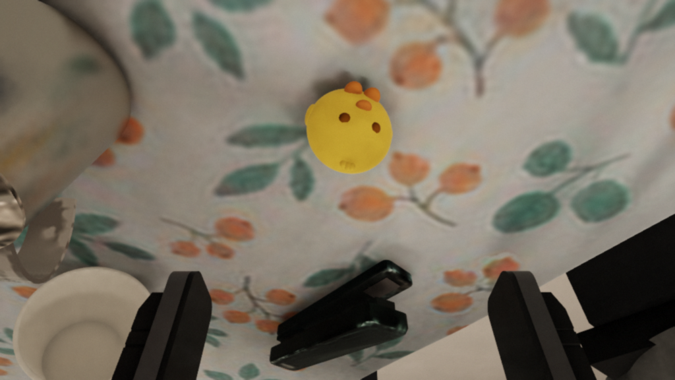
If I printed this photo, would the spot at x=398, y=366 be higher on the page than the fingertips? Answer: No.
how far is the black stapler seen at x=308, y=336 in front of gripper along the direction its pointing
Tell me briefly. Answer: 5.7 centimetres.
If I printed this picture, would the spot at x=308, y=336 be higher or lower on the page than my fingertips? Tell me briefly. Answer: In the picture, the spot at x=308, y=336 appears lower than the fingertips.
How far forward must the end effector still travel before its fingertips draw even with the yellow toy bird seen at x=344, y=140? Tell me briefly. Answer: Estimated 5.3 centimetres.
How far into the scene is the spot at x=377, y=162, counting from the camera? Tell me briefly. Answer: I'd say 16.7 centimetres.
